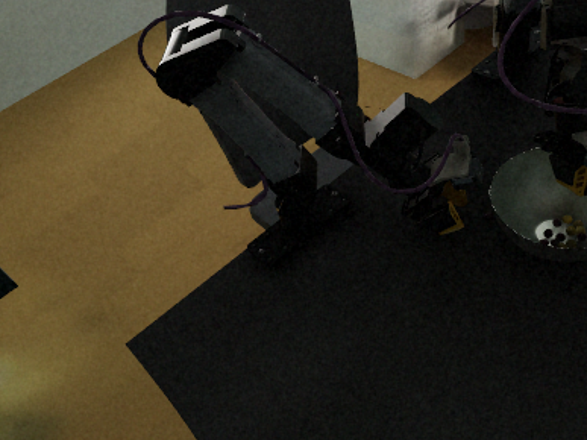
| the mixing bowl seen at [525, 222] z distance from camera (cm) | 90.9 |
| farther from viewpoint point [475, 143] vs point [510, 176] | point [475, 143] |
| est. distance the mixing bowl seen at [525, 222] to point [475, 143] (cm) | 22.1 |
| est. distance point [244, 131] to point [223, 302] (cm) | 29.7 |
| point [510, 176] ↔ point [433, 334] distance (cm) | 29.3 |
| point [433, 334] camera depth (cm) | 81.9 |
